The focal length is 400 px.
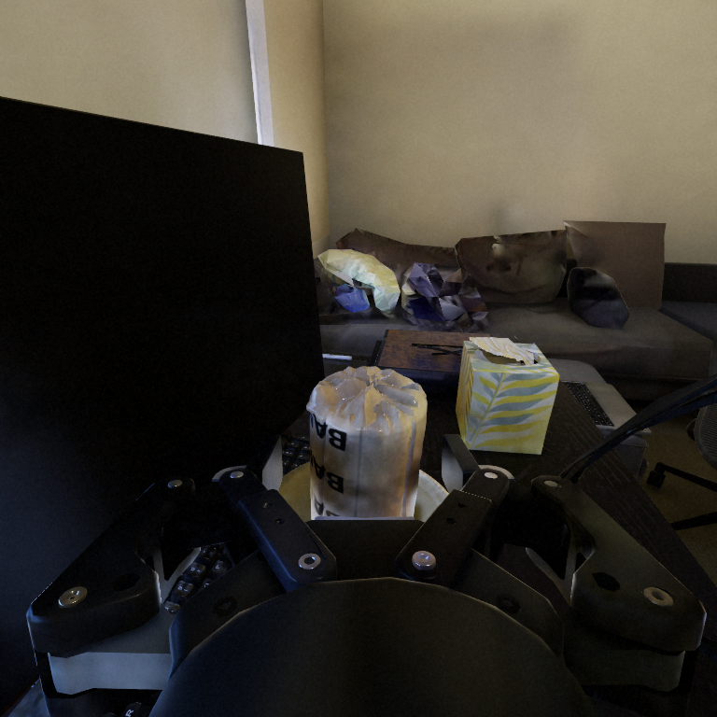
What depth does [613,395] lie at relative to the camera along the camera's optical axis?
133.2cm

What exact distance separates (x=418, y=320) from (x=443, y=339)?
1.093 meters

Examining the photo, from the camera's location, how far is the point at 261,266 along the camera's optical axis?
0.409 meters

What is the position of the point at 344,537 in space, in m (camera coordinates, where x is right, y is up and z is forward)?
(-0.004, -0.048, 0.108)

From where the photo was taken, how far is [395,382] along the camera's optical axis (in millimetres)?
172

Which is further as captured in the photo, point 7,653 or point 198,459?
point 198,459

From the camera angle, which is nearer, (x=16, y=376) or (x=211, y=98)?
(x=16, y=376)

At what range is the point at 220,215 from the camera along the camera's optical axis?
0.347 metres

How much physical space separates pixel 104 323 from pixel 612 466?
0.621 meters

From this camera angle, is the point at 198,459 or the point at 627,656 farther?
the point at 198,459

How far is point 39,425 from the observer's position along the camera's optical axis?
0.225m

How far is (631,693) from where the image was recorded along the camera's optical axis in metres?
0.086

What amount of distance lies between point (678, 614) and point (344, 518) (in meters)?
0.078

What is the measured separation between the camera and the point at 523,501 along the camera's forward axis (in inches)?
5.18

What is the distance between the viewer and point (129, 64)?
89.4 cm

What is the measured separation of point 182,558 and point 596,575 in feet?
0.387

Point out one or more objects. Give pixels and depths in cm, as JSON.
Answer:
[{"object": "tissue box", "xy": [507, 409], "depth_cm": 55.7}, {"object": "white cylinder", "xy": [344, 438], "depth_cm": 14.8}]

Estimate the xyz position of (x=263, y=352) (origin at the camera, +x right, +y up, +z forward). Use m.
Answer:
(-0.100, 0.006, 0.424)
